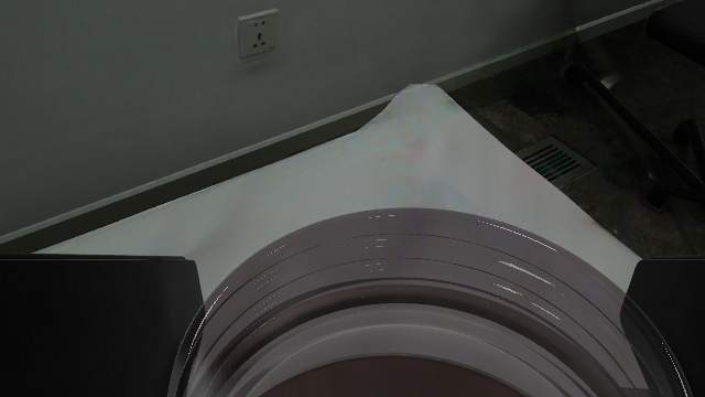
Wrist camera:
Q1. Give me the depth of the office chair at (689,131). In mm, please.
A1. 1699

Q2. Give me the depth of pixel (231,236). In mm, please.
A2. 374

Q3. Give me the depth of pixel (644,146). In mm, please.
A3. 1744

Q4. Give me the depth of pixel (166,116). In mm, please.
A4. 1285

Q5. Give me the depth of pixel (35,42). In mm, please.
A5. 1038

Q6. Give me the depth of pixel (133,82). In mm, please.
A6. 1193

